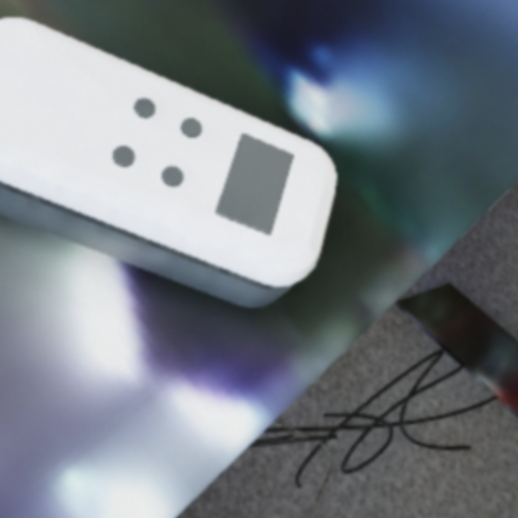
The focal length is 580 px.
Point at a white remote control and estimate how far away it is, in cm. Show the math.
Pixel: (202, 212)
Edge pixels: (97, 249), (170, 81)
Size in the image = √((170 - 97)² + (249 - 81)²) = 183 px
True size ≈ 3.8 cm
Distance from the camera = focal length · true size / size in the image = 580 · 3.8 / 183 = 12.0 cm
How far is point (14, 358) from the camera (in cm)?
12.0
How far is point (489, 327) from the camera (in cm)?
104.9
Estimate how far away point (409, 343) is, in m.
1.007
